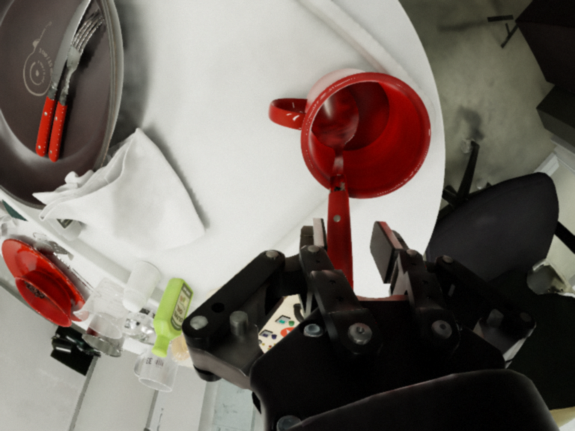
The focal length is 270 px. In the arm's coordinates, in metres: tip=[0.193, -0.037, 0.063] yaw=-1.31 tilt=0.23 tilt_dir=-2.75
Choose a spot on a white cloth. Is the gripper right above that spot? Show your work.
White cloth: pixel (146, 211)
Going straight down, the gripper lands at: (345, 231)
Error right in the picture ≈ -0.191 m
Error up in the picture ≈ -0.053 m, ignoring height (the point only appears above the landing spot because of the viewpoint)
Picture right, in the arm's axes = (cos(yaw), sin(yaw)) = (cos(-1.31), sin(-1.31)) = (0.258, -0.966)
Picture up, in the arm's axes = (-sin(yaw), cos(yaw)) = (0.966, 0.258)
Move = error right · picture right + error up · picture up = -0.191 · (0.258, -0.966) + (-0.053) · (0.966, 0.258) = (-0.100, 0.171) m
New position = tip + move = (0.193, -0.037) + (-0.100, 0.171) = (0.093, 0.134) m
Length of the move = √((-0.100)² + 0.171²) = 0.198 m
Lined up (within 0.02 m)? 0.198 ≥ 0.02, so no
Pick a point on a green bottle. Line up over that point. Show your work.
Green bottle: pixel (175, 298)
Going straight down, the gripper lands at: (345, 231)
Error right in the picture ≈ -0.190 m
Error up in the picture ≈ -0.195 m
Picture right, in the arm's axes = (cos(yaw), sin(yaw)) = (cos(-1.31), sin(-1.31)) = (0.258, -0.966)
Picture up, in the arm's axes = (-sin(yaw), cos(yaw)) = (0.966, 0.258)
Move = error right · picture right + error up · picture up = -0.190 · (0.258, -0.966) + (-0.195) · (0.966, 0.258) = (-0.237, 0.133) m
New position = tip + move = (0.193, -0.037) + (-0.237, 0.133) = (-0.044, 0.096) m
Length of the move = √((-0.237)² + 0.133²) = 0.272 m
Lined up to begin with (within 0.02 m)? 0.272 ≥ 0.02, so no
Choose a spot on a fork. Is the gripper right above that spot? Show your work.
Fork: pixel (55, 135)
Going straight down, the gripper lands at: (345, 231)
Error right in the picture ≈ -0.304 m
Error up in the picture ≈ 0.042 m
Picture right, in the arm's axes = (cos(yaw), sin(yaw)) = (cos(-1.31), sin(-1.31)) = (0.258, -0.966)
Picture up, in the arm's axes = (-sin(yaw), cos(yaw)) = (0.966, 0.258)
Move = error right · picture right + error up · picture up = -0.304 · (0.258, -0.966) + 0.042 · (0.966, 0.258) = (-0.038, 0.304) m
New position = tip + move = (0.193, -0.037) + (-0.038, 0.304) = (0.155, 0.267) m
Length of the move = √((-0.038)² + 0.304²) = 0.306 m
Lined up (within 0.02 m)? 0.306 ≥ 0.02, so no
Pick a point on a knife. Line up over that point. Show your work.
Knife: pixel (67, 37)
Going straight down, the gripper lands at: (345, 231)
Error right in the picture ≈ -0.264 m
Error up in the picture ≈ 0.146 m
Picture right, in the arm's axes = (cos(yaw), sin(yaw)) = (cos(-1.31), sin(-1.31)) = (0.258, -0.966)
Picture up, in the arm's axes = (-sin(yaw), cos(yaw)) = (0.966, 0.258)
Move = error right · picture right + error up · picture up = -0.264 · (0.258, -0.966) + 0.146 · (0.966, 0.258) = (0.073, 0.293) m
New position = tip + move = (0.193, -0.037) + (0.073, 0.293) = (0.266, 0.256) m
Length of the move = √(0.073² + 0.293²) = 0.302 m
Lined up to begin with (within 0.02 m)? 0.302 ≥ 0.02, so no
